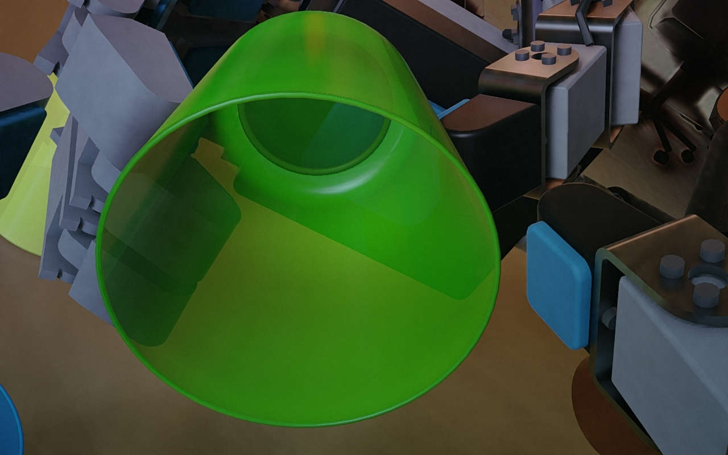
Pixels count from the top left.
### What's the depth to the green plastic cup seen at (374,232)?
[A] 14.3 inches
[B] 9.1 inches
B

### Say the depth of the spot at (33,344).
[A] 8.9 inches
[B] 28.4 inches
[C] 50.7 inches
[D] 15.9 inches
D

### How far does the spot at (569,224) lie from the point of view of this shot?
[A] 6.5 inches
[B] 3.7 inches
A

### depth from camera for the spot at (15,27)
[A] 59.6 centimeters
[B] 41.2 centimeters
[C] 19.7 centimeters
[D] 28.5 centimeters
A

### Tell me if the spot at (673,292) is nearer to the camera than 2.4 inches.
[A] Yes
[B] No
B

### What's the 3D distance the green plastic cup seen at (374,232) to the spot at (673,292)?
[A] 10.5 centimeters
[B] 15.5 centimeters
A

